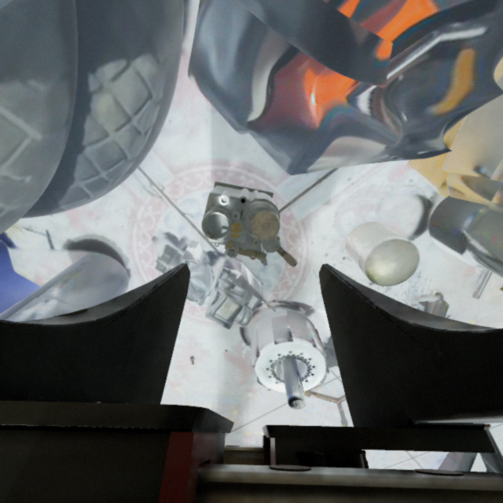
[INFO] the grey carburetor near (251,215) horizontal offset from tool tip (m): 0.003 left
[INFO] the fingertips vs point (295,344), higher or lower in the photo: higher
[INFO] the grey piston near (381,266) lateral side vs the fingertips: right
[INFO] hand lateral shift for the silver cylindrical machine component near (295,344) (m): 0.052 right
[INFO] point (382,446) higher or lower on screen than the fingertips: lower
